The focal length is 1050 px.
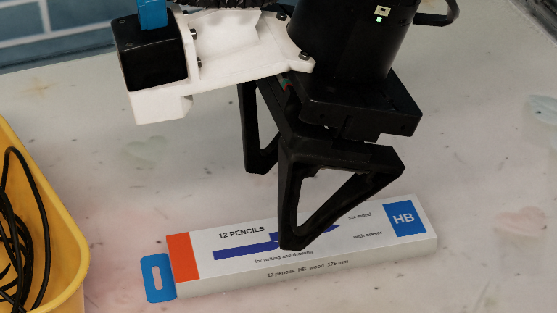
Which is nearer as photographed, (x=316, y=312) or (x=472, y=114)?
(x=316, y=312)

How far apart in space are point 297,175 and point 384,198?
0.243 metres

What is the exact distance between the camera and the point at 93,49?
981mm

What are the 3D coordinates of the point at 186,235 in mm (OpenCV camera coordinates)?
(-64, 55, 728)

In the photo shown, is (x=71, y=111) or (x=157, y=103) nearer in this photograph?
(x=157, y=103)

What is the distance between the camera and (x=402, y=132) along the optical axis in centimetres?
51.9

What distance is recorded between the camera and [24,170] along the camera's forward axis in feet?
2.319

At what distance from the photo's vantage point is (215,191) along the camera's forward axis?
0.789 metres

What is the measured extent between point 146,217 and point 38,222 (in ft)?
0.267

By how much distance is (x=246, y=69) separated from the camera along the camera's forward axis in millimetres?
507

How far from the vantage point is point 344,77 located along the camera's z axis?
1.698 ft

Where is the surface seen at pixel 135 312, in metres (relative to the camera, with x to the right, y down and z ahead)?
(-0.095, 0.104, 0.695)

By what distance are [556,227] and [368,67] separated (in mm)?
295

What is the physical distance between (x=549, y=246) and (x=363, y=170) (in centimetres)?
26.6

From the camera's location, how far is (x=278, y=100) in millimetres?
519

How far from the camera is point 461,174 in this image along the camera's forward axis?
0.798m

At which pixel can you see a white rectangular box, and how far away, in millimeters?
(220, 261), 707 millimeters

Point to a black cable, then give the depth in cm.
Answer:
[22,284], 67.8 cm
